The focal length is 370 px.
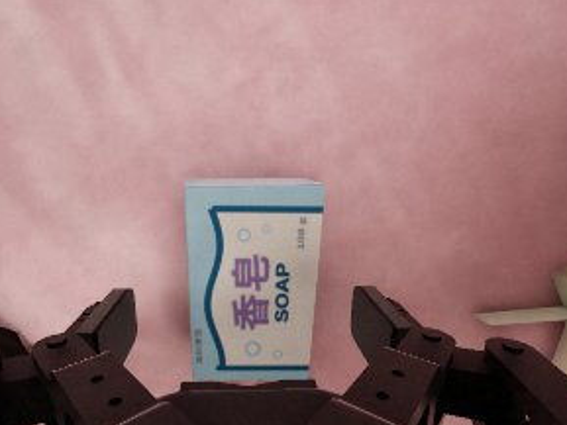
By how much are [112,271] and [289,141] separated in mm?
118

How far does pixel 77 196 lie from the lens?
0.184m

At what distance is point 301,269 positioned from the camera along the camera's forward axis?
169 millimetres

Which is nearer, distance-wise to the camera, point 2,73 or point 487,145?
point 2,73

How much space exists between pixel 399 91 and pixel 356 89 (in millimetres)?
22

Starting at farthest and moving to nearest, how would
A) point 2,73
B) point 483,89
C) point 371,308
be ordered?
point 483,89 > point 2,73 > point 371,308

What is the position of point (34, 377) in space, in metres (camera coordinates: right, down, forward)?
(-0.062, 0.041, 0.083)

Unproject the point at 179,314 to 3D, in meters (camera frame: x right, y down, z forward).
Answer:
(-0.061, 0.059, 0.201)

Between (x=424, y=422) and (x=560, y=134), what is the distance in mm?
190

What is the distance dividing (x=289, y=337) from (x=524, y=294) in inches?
5.70

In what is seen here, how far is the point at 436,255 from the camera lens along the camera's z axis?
0.696 feet

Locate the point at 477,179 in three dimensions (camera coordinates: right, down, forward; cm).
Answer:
(10.1, -1.6, 20.7)

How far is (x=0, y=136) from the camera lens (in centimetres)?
17.5

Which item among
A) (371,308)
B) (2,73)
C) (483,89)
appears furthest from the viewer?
(483,89)

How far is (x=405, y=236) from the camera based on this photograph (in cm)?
20.8

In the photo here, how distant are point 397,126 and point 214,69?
0.096 m

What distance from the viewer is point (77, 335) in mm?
93

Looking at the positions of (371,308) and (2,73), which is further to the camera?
(2,73)

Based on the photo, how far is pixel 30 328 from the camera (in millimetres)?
193

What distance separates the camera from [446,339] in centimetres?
10.1

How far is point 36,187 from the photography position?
181mm

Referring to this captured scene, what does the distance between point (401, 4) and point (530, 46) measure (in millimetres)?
68
